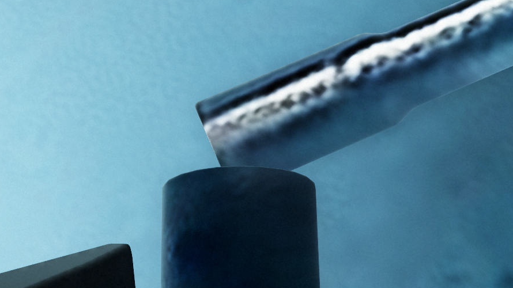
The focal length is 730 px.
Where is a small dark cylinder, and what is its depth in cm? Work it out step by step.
Position in the image: (232, 249)
Edges: (160, 284), (319, 278)
Size in pixels = sqrt((319 - 160)^2 + (284 - 278)^2) = 159 px
Actual size: about 2.3 cm
Distance from the camera = focal length * actual size / size in pixels = 730 * 2.3 / 159 = 10.6 cm
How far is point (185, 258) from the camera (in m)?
0.102
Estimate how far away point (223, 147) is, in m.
0.112
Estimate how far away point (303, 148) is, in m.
0.115
